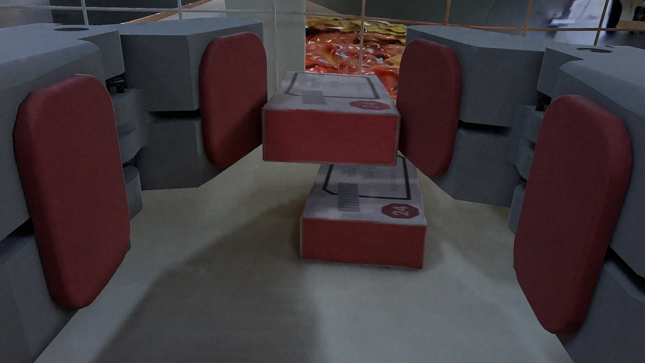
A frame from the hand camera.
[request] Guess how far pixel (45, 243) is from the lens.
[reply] 0.058 m.
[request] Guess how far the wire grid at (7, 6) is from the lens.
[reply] 0.311 m.
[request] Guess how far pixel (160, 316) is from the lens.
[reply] 0.113 m.
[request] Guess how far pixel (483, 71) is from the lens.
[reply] 0.095 m.
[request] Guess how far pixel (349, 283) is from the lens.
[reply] 0.128 m.
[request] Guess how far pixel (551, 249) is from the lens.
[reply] 0.064 m.
